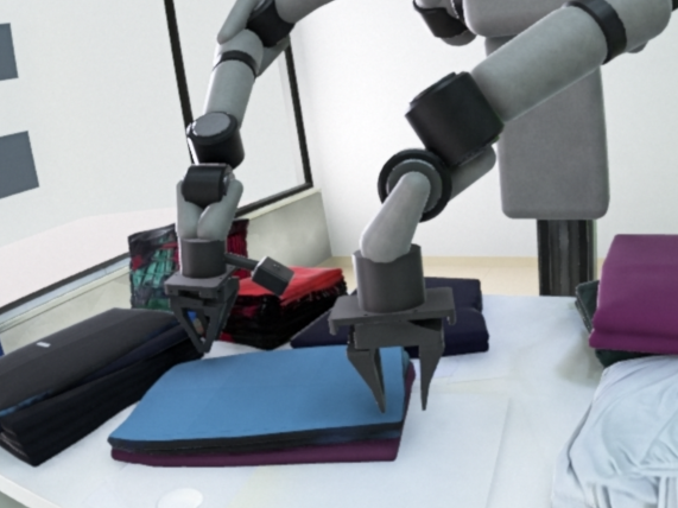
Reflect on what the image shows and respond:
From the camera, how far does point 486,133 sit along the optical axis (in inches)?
16.39

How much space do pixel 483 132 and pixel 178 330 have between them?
1.597 feet

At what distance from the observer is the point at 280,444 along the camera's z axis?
1.647ft

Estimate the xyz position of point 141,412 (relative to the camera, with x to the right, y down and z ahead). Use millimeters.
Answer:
(-212, 168, 581)

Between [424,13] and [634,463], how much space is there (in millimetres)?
714

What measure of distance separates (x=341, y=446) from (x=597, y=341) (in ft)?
0.903

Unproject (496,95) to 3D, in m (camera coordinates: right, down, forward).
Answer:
(0.121, -0.123, 0.424)

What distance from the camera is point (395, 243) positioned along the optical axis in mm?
441

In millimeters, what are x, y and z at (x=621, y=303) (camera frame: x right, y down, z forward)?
(289, 46, 543)

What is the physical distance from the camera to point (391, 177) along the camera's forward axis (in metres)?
0.434

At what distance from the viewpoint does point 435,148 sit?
43.4 centimetres

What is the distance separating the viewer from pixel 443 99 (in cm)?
41.3

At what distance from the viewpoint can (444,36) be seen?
87.0 cm

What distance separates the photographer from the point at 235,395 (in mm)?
583

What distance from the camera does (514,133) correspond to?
816mm
